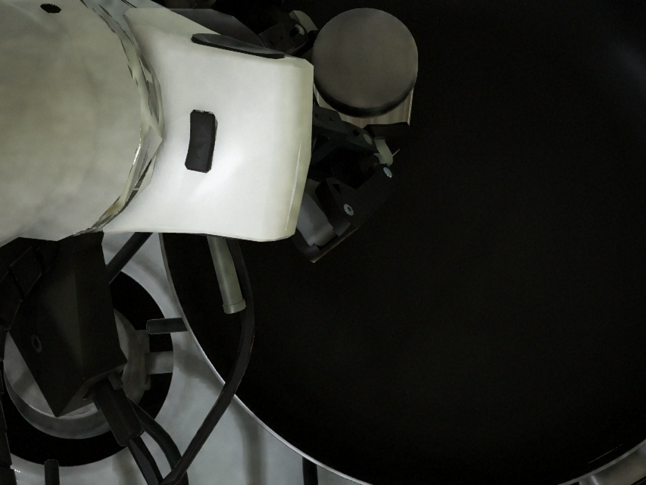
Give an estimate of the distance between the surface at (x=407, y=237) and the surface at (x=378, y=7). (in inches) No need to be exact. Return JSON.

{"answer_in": 4}

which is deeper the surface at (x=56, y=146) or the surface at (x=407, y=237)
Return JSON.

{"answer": "surface at (x=407, y=237)"}

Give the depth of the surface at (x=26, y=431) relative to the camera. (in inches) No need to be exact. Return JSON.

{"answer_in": 44}

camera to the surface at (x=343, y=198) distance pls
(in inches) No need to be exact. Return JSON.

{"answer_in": 34}

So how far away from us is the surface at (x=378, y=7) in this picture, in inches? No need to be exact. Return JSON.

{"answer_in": 40}

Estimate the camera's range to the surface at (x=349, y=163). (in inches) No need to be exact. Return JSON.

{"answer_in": 36}

